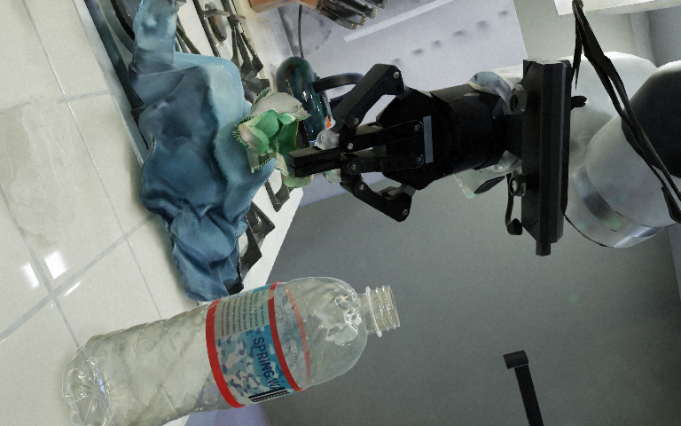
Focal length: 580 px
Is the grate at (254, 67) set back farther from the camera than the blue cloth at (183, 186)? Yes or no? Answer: yes
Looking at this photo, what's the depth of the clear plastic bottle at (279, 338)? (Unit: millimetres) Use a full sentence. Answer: From where the picture was taken, the clear plastic bottle at (279, 338) is about 311 mm away.
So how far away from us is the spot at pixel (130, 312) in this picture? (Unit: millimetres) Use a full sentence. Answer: The spot at pixel (130, 312) has a depth from the camera of 436 mm.
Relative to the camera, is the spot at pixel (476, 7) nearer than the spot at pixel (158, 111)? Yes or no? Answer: no
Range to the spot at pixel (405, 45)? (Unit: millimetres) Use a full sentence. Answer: The distance from the camera to the spot at pixel (405, 45) is 1938 mm.
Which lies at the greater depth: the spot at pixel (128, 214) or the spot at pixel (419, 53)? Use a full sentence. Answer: Between the spot at pixel (419, 53) and the spot at pixel (128, 214), the one that lies farther from the camera is the spot at pixel (419, 53).
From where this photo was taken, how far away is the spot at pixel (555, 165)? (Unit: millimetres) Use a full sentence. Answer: In this image, the depth of the spot at pixel (555, 165) is roughly 416 mm.
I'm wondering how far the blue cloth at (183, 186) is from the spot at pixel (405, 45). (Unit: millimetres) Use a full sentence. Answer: Taking depth into account, the spot at pixel (405, 45) and the blue cloth at (183, 186) are 1553 mm apart.
